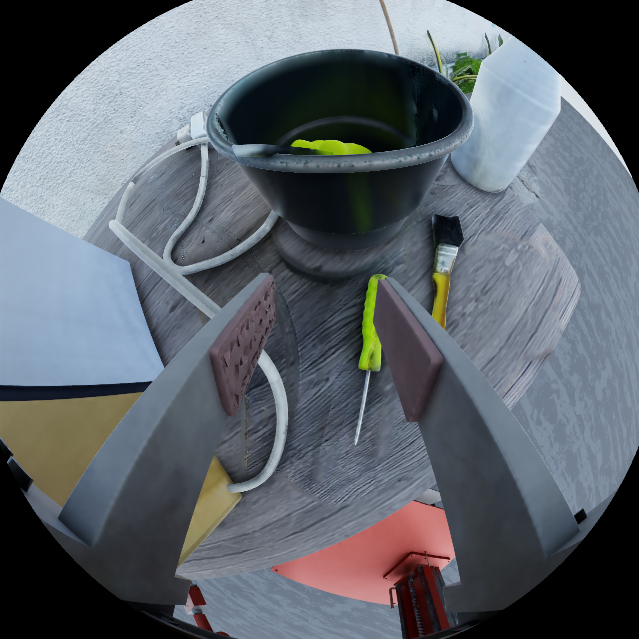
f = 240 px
Range to the small green screwdriver at x=370, y=338, in millimetres?
=> 177 millimeters
The white spray bottle at x=499, y=153 is how far from the dark pot at x=328, y=98, in millimetres?
=> 169 millimeters
Work out how much farther the point at x=516, y=251 lies from the camera than the dark pot at x=328, y=98 does. Measure in millimetres.
=> 33 millimeters
Please tell me the depth of the white power cord at x=131, y=242 as seen from the camera. Measure in millimetres.
=> 121 millimeters
Find the real distance, not the image one, between the small green screwdriver at x=370, y=338 and the white power cord at x=131, y=242. Measure in millimetres.
=> 190 millimeters
